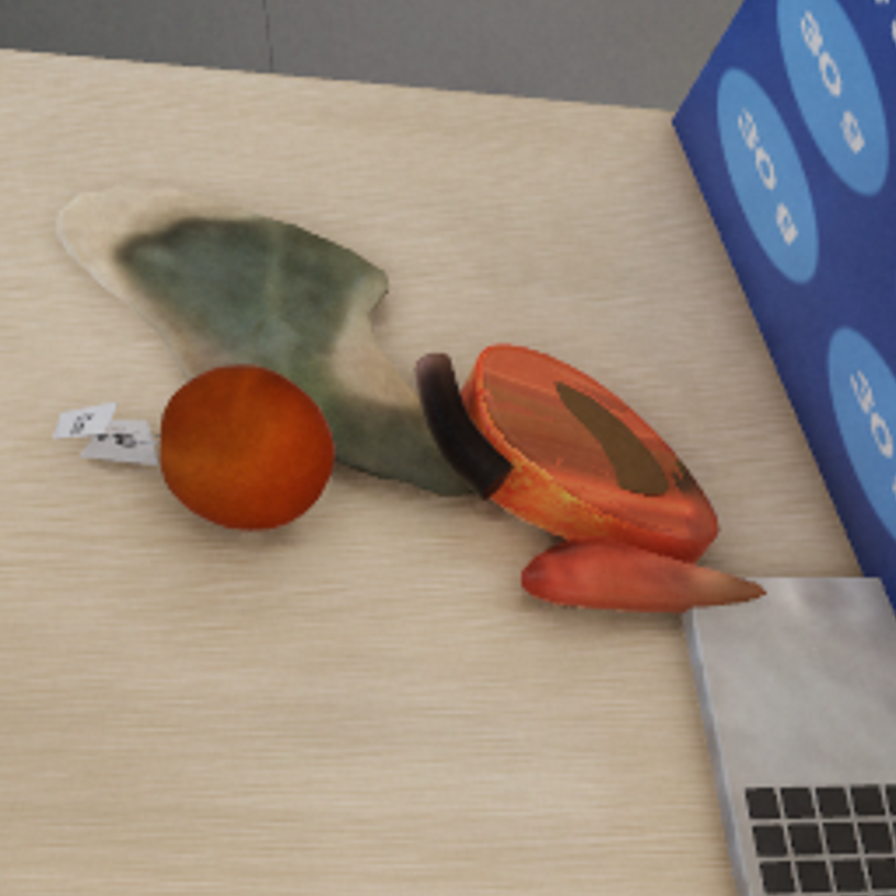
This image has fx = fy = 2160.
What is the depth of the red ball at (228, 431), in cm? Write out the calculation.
Real size ≈ 7.8 cm
Edge pixels: (182, 385), (307, 510)
Size in pixels = √((307 - 182)² + (510 - 385)²) = 177 px
Depth = focal length × real size / size in pixels = 2160 × 7.8 / 177 = 95.2 cm
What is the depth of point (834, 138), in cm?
99.8
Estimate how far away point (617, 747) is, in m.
0.982
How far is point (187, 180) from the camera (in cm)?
106.2
